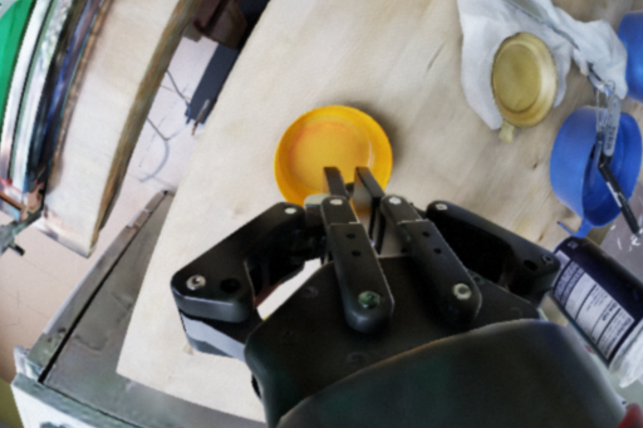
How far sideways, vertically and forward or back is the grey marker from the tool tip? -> 220 millimetres to the right; 46 millimetres up; 8 millimetres forward
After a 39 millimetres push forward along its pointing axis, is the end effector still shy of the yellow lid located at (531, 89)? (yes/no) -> yes
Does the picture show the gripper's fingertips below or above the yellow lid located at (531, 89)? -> below
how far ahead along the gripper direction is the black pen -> about 9 millimetres
